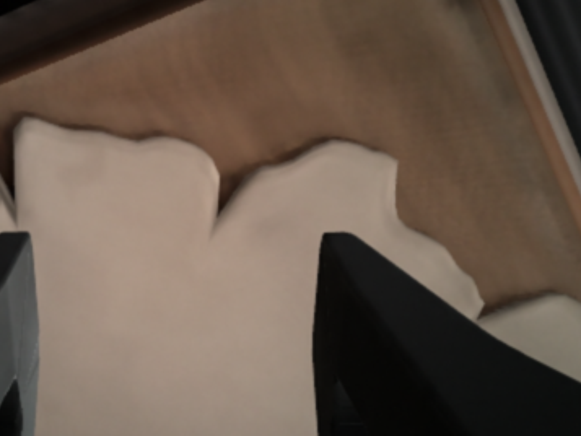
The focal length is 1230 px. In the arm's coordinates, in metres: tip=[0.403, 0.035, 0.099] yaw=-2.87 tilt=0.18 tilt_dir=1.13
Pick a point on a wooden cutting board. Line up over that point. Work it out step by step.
Wooden cutting board: at (508, 148)
Going straight down, the gripper lands: above the image
Gap right in the image ≈ 0.041 m
Gap up in the image ≈ -0.028 m
Image right, in the arm's axes = (cos(yaw), sin(yaw)) = (cos(-2.87), sin(-2.87)) = (-0.963, -0.268)
Image up, in the arm's axes = (-sin(yaw), cos(yaw)) = (0.268, -0.963)
Move = gap right × image right + gap up × image up = 0.041 × (-0.963, -0.268) + (-0.028) × (0.268, -0.963) = (-0.047, 0.016) m
New position = tip + move = (0.403, 0.035) + (-0.047, 0.016) = (0.356, 0.051) m
Distance to move = √((-0.047)² + 0.016²) = 0.050 m
Lined up already (within 0.02 m)? 0.050 ≥ 0.02, so no
